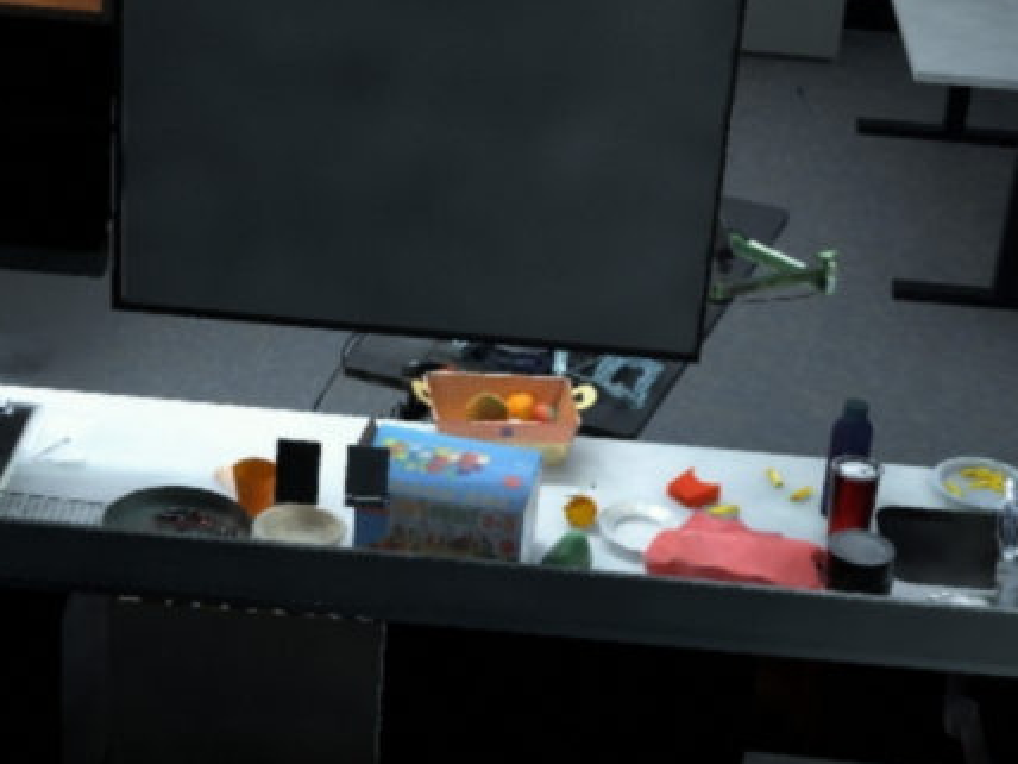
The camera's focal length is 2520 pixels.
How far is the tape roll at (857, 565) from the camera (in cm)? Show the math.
Actual span ≈ 11.0 cm
Edges: (825, 553), (891, 566)
Span in pixels = √((891 - 825)² + (566 - 553)²) = 67 px
Depth = focal length × actual span / span in pixels = 2520 × 11.0 / 67 = 413.7 cm
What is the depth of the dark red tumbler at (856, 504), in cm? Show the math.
Actual span ≈ 8.1 cm
Edges: (828, 503), (874, 506)
Span in pixels = √((874 - 828)² + (506 - 503)²) = 46 px
Depth = focal length × actual span / span in pixels = 2520 × 8.1 / 46 = 443.7 cm
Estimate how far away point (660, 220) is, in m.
3.768
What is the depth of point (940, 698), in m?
4.666
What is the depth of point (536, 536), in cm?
435.1
